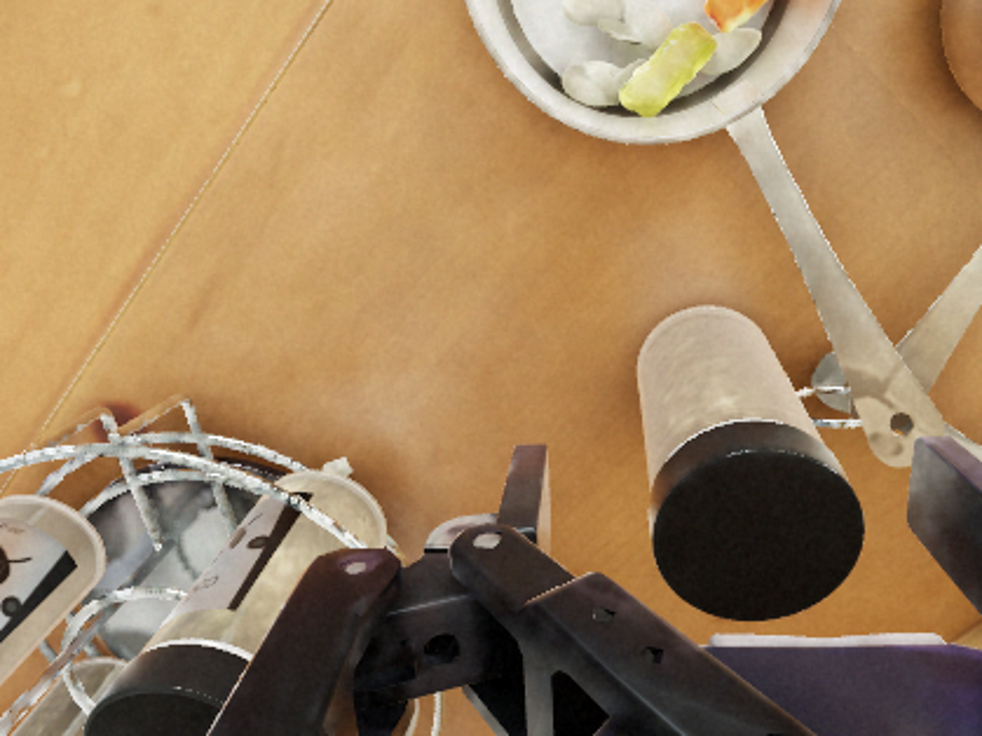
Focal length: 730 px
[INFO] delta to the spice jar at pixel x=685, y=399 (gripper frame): Left by 0.7 centimeters, up by 1.1 centimeters, forward by 1.2 centimeters
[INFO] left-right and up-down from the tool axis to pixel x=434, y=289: Left by 7.9 centimeters, up by 2.6 centimeters
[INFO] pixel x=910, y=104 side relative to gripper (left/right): Right
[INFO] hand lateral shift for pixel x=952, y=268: Right by 7.9 centimeters
